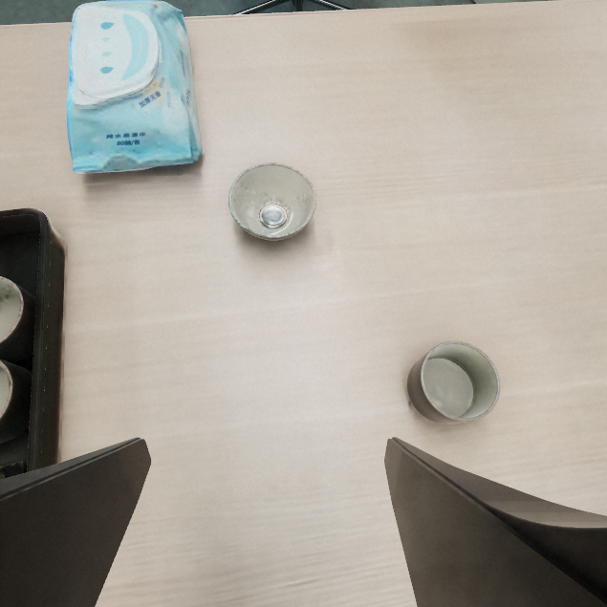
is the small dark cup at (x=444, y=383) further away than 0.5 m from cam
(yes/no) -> no
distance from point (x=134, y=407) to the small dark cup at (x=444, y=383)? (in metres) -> 0.238
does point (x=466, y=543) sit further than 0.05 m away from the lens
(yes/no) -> yes
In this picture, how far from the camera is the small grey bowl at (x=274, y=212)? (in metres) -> 0.370
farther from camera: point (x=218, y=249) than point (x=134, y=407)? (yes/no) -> yes
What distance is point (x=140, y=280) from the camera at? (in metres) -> 0.350
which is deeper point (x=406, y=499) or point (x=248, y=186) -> point (x=248, y=186)
